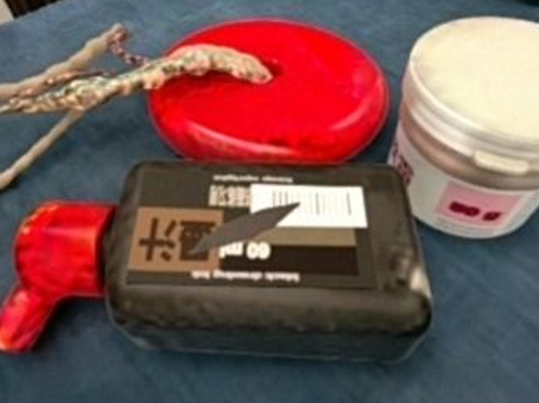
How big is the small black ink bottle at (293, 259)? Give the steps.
Actual size ≈ 8.0 cm
Edge pixels: (98, 253), (425, 264)
Apparent size = √((425 - 98)² + (264 - 253)²) = 327 px
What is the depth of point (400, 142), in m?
0.13
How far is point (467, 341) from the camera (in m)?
0.11
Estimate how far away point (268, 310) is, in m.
0.09
